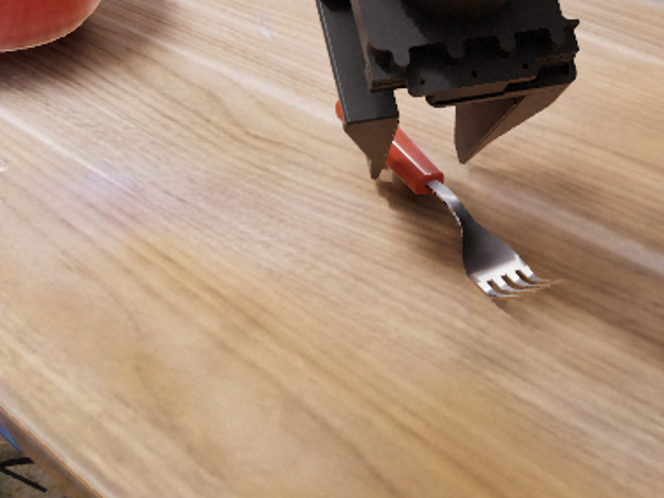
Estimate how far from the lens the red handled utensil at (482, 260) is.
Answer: 33.5 centimetres.
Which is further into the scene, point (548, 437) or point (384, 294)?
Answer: Point (384, 294).
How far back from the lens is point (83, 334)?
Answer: 31.6 centimetres.
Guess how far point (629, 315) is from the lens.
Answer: 31.0 centimetres.
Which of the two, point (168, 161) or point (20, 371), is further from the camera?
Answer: Point (168, 161).
